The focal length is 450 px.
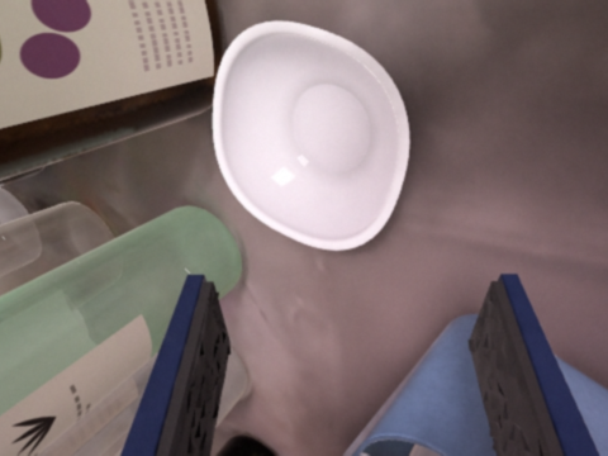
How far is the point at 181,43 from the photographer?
0.22 metres

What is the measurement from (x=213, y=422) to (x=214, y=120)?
159mm

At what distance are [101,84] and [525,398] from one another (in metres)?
0.19

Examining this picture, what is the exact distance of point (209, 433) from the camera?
0.10 metres

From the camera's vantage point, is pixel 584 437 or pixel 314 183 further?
pixel 314 183

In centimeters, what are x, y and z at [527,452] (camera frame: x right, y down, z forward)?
(4.0, 4.0, 7.8)

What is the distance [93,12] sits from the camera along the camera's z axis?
0.18 metres

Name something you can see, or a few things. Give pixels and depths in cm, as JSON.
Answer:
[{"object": "white square bowl", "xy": [278, 150], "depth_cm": 24.3}]

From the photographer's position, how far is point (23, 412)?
0.20 metres

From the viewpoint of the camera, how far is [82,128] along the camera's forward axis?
0.19 metres

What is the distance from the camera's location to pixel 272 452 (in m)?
0.40

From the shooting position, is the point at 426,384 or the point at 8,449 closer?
the point at 426,384

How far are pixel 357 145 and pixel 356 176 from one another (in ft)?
0.05

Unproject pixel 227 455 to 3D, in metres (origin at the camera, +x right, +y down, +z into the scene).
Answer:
(-0.065, 0.196, 0.396)

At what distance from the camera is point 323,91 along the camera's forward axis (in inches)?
8.74

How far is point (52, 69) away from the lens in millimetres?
171

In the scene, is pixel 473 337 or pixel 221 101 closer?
pixel 473 337

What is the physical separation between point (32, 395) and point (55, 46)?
0.14 m
